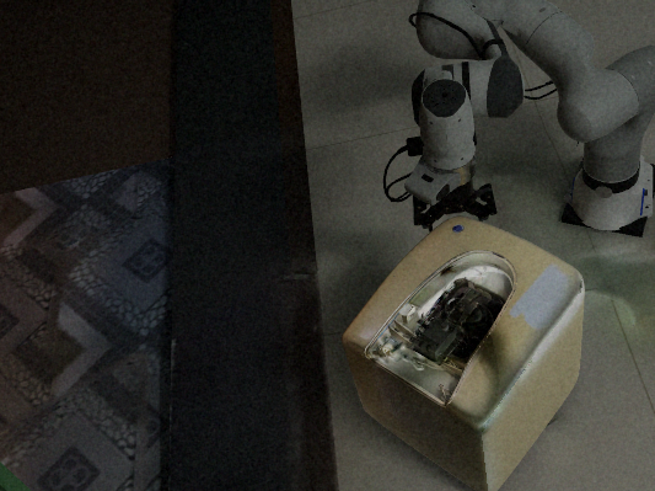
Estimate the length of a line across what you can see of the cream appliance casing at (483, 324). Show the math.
True size ~ 44.2 cm
Endpoints: (401, 439), (540, 247)
Apparent size = sqrt((540 - 401)**2 + (439 - 247)**2) = 237 px
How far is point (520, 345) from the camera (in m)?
1.372
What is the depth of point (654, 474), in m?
1.519
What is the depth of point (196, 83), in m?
2.587
